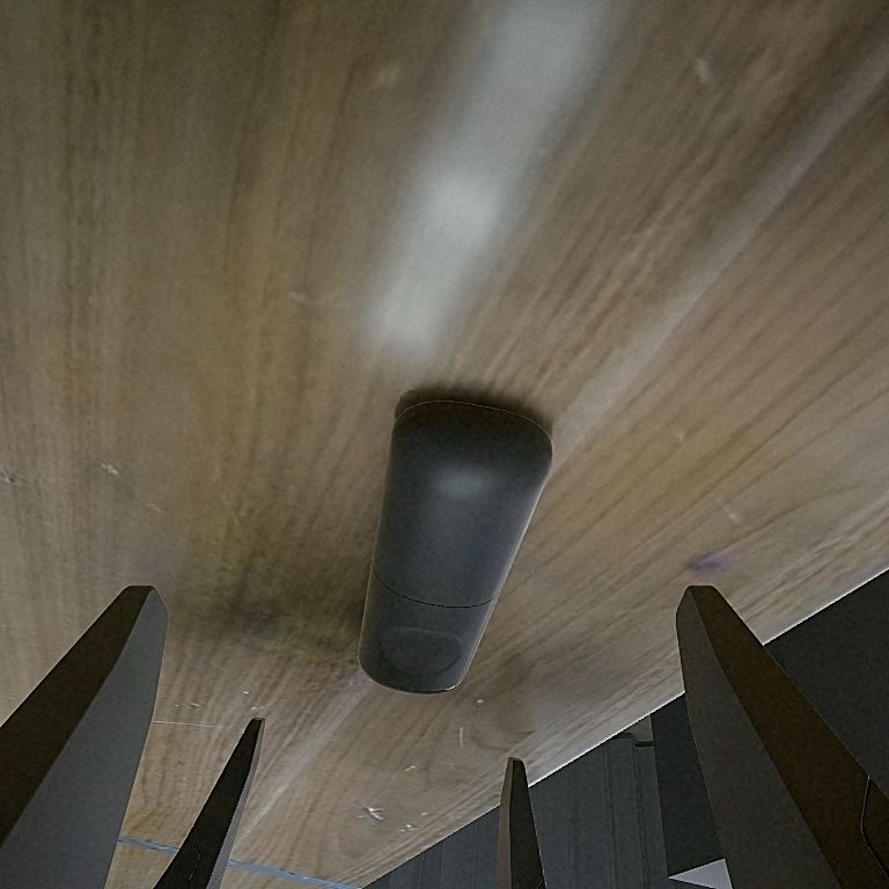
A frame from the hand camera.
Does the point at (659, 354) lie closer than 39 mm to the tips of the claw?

no

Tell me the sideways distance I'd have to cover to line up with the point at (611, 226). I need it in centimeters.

3.7 cm right

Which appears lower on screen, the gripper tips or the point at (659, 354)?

the gripper tips

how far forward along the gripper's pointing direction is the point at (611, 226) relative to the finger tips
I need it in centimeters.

6.7 cm

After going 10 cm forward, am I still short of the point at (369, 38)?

no

